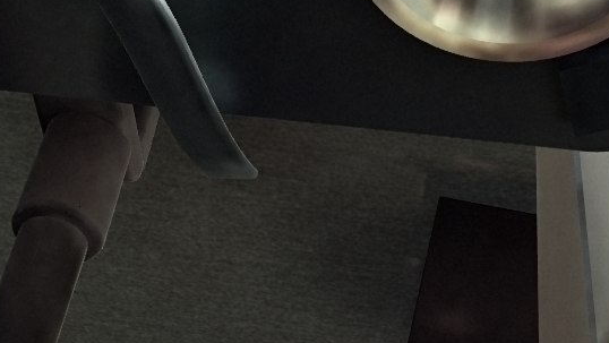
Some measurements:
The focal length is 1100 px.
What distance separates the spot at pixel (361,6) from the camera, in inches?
10.2

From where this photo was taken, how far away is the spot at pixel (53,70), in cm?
29.0

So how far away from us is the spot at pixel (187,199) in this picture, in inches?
59.0

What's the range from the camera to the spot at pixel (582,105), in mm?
264

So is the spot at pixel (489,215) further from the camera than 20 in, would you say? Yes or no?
yes

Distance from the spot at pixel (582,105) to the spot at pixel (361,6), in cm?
5.9

